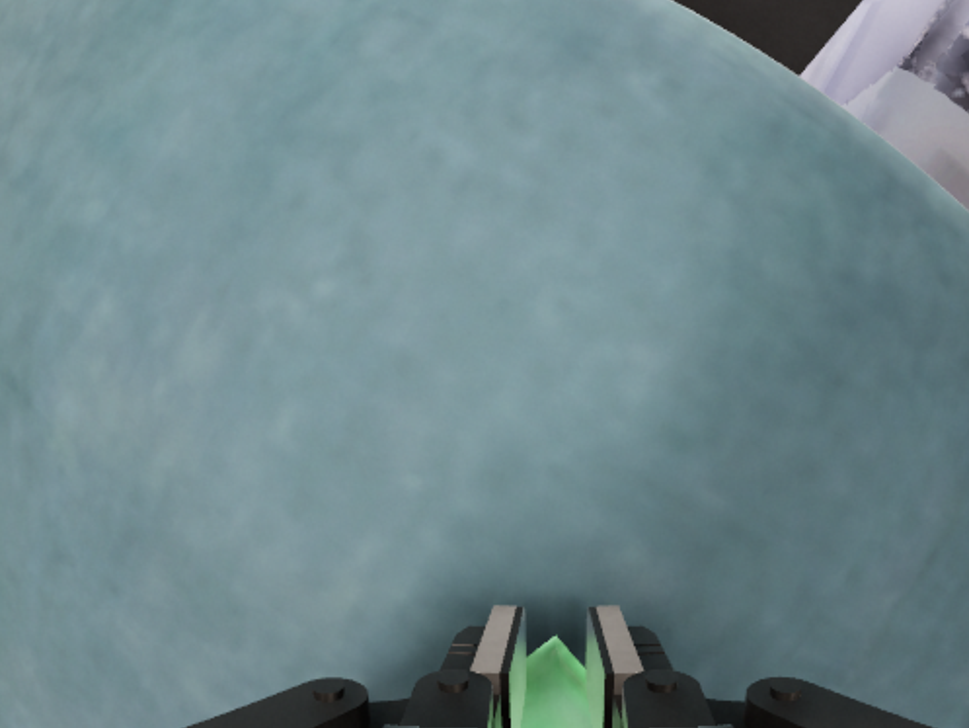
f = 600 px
**How far to the side of the end effector does the surface at <962, 485> lie?
A: left by 112 mm
B: right by 112 mm**
B: right by 112 mm

**From the wrist camera view, how far is the surface at <326, 180> from the fingertips?
A: 124 mm
B: 71 mm**
A: 124 mm

**To aim straight at the surface at <962, 485>, how far up or down in the end effector's frame should the gripper travel?
A: up by 32 mm
B: down by 32 mm**
A: up by 32 mm

**Report the distance the surface at <962, 485> lies ahead of the fingertips along the gripper's heading.
A: 18 mm
B: 34 mm**
A: 18 mm

